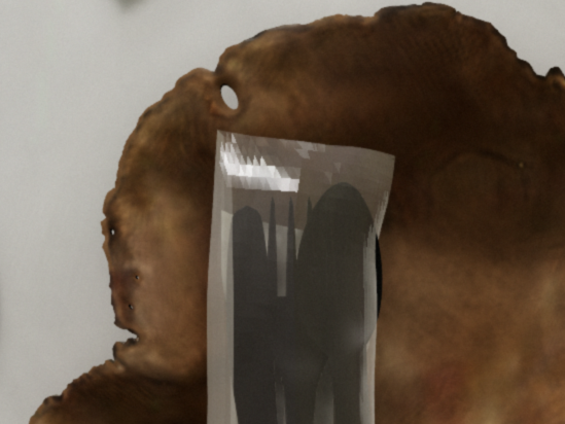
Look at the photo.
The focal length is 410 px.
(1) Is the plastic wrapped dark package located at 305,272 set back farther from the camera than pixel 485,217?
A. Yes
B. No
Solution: B. No
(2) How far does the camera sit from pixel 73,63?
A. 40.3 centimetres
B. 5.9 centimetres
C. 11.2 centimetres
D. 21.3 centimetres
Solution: D. 21.3 centimetres
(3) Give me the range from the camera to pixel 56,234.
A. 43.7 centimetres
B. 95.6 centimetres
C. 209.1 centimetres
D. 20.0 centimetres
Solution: D. 20.0 centimetres
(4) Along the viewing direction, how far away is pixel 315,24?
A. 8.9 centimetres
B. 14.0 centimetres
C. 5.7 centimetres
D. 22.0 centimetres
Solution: B. 14.0 centimetres
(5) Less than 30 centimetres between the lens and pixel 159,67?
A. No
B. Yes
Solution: B. Yes
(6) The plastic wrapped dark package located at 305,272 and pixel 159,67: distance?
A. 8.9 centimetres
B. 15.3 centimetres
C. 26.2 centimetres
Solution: B. 15.3 centimetres
